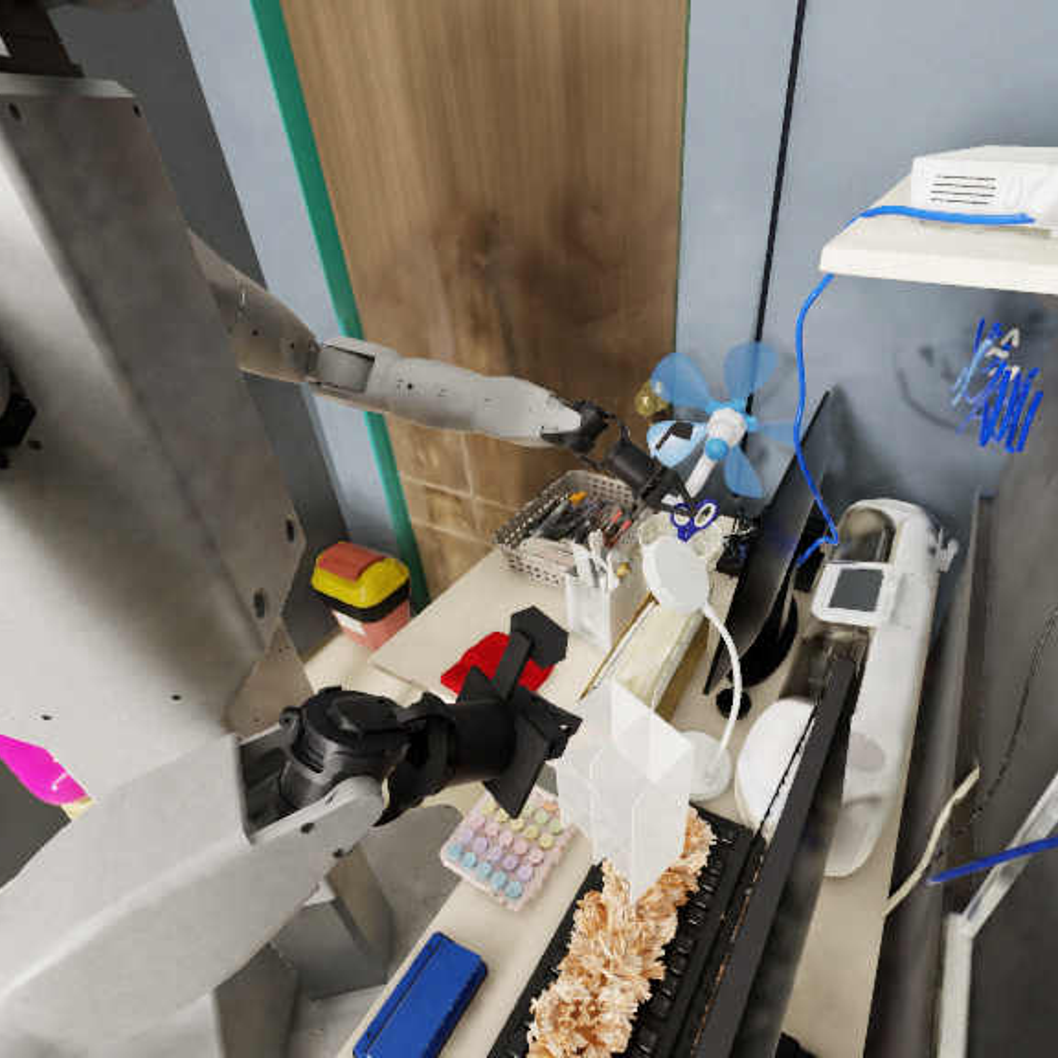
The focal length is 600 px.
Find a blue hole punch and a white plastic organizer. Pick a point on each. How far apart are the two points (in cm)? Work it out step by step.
Blue hole punch: at (438, 985), depth ≈ 57.0 cm
White plastic organizer: at (629, 776), depth ≈ 54.6 cm
Offset across the image ≈ 27.4 cm
Depth offset = 57.0 − 54.6 = 2.4 cm
Straight-line distance = √(offset across the image² + depth offset²) = √(27.4² + 2.4²) = 27.5 cm
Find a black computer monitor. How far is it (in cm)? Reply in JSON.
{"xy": [735, 978], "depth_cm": 28.1}
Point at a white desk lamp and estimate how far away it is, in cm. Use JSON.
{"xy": [671, 575], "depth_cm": 64.5}
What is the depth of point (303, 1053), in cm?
94.7
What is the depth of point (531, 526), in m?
1.176
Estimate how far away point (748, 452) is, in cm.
117.6
